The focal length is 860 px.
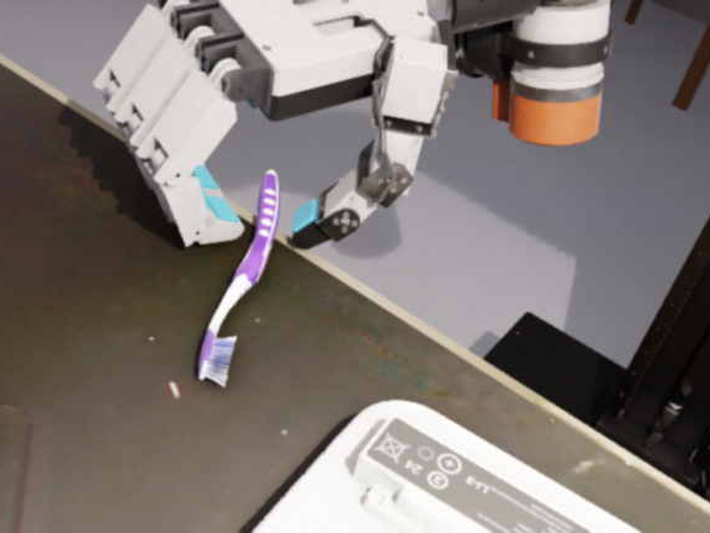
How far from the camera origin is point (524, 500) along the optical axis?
0.38 m

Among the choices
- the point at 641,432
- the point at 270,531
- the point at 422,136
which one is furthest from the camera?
the point at 641,432

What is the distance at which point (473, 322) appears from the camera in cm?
186.2

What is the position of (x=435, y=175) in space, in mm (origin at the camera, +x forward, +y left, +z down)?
(2260, -213, -239)

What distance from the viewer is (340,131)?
2.35 meters

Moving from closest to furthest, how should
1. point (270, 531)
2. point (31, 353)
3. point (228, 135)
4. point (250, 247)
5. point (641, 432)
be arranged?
point (270, 531)
point (31, 353)
point (250, 247)
point (641, 432)
point (228, 135)

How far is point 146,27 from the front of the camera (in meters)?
0.50

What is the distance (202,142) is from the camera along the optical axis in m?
0.47

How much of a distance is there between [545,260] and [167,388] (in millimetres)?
1697

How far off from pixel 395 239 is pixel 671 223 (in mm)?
778

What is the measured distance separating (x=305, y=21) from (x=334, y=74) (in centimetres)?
3.6

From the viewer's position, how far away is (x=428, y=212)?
2.13m

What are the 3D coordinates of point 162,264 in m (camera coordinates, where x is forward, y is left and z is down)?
(0.534, 0.120, -0.001)

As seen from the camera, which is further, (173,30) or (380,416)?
(173,30)

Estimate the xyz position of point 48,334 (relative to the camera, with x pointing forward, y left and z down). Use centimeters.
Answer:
(47.7, 17.0, 3.8)

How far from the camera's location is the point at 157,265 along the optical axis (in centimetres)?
53.2

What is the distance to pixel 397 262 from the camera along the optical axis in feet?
6.47

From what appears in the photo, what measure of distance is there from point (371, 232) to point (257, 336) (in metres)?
1.55

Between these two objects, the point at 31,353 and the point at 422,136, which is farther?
the point at 422,136

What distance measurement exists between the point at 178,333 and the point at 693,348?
750 millimetres

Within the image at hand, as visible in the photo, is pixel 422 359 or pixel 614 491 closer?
pixel 614 491

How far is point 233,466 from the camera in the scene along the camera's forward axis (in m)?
0.43

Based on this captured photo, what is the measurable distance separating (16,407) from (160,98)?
0.18 m
